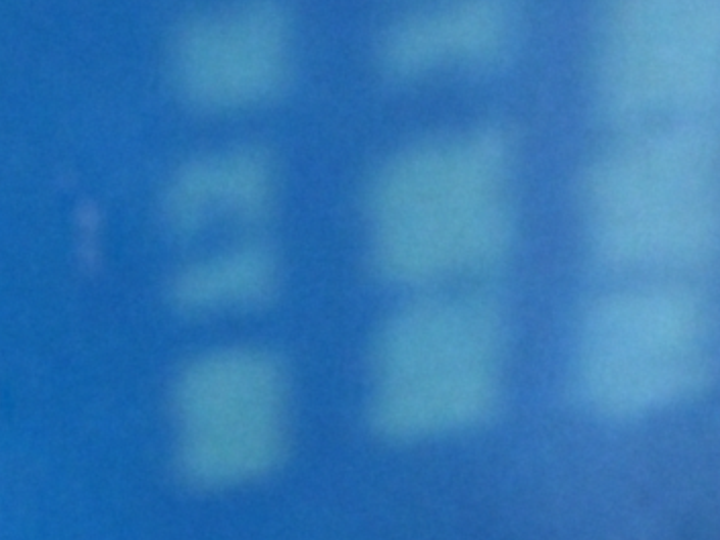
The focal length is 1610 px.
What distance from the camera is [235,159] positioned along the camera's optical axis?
2.42 inches

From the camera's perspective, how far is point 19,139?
6.1 centimetres

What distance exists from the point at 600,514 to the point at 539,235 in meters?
0.014

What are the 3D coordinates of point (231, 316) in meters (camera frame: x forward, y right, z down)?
(0.065, -0.005, 0.002)

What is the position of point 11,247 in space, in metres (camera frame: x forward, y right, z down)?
(0.063, -0.014, -0.001)

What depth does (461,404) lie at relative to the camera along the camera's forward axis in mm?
67

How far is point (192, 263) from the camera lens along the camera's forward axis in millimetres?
64

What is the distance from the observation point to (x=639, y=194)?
0.062 meters

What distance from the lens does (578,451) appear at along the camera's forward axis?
6.8 cm

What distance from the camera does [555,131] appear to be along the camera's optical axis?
61 mm

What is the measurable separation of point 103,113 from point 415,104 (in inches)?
0.46

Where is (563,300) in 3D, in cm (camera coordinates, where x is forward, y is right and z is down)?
(6.4, 0.8, 0.1)

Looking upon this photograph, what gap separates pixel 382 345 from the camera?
6.5 cm

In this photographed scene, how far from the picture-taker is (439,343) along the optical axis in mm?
65
